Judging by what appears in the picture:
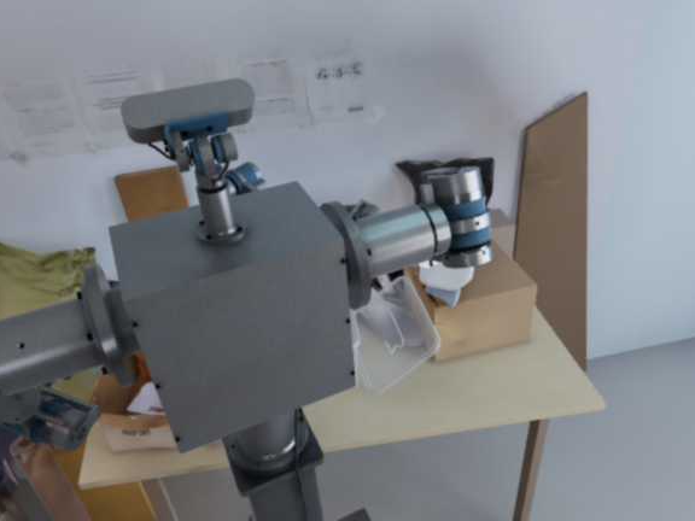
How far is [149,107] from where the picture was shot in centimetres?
68.6

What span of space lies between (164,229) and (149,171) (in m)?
1.06

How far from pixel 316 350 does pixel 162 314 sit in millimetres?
228

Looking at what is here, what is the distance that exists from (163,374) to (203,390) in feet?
0.21

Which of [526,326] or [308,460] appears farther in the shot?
[526,326]

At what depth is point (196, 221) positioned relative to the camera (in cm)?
80.1

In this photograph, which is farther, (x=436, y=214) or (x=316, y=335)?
(x=436, y=214)

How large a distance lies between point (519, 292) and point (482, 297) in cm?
11.5

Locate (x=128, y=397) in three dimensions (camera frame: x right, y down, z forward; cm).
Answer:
(-61.4, 38.6, 167.2)

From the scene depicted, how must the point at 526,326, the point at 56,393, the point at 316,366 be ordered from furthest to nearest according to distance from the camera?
the point at 526,326
the point at 56,393
the point at 316,366

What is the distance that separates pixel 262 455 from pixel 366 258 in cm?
40.1

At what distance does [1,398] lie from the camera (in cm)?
86.5

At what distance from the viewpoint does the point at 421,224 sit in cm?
86.7

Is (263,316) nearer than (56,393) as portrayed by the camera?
Yes

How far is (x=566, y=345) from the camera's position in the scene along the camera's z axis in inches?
98.58

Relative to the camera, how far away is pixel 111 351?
707mm

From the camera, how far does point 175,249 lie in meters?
0.75

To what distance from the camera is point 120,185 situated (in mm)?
1768

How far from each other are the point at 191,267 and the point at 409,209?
0.34 meters

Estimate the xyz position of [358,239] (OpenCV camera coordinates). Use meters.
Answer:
(0.016, -0.029, 0.799)

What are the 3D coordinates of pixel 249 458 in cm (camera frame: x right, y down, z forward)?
(-16.2, 32.9, 97.2)

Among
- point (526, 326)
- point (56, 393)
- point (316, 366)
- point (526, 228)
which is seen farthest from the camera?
point (526, 228)

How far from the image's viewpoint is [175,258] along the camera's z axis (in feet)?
2.39
